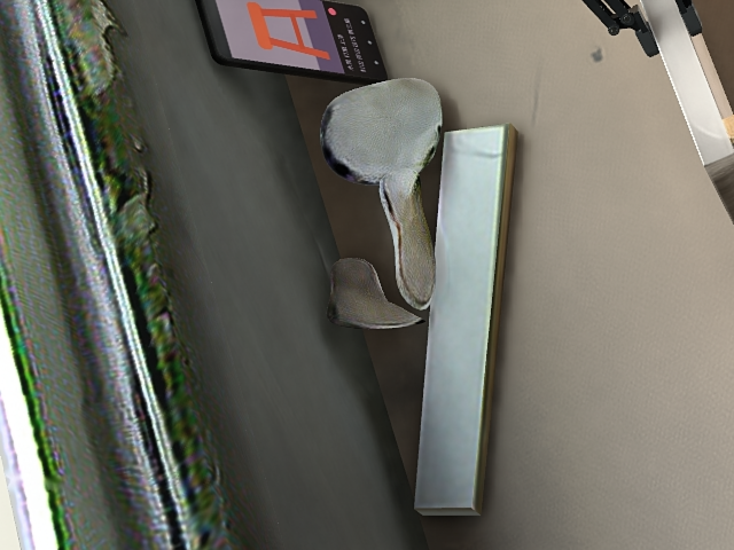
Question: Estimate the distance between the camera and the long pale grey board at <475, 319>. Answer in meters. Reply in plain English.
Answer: Along the camera's viewing axis, the long pale grey board at <475, 319> is 1.92 metres out.

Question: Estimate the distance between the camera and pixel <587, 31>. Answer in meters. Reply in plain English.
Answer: The z-distance from the camera to pixel <587, 31> is 1.99 metres.

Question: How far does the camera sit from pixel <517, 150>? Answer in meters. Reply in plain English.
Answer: The depth at pixel <517, 150> is 1.98 metres.

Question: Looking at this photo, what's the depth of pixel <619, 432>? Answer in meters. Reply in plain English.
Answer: From the lens, pixel <619, 432> is about 1.87 metres away.

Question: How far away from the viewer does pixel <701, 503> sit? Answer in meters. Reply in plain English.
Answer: The estimated depth of pixel <701, 503> from the camera is 1.83 metres.

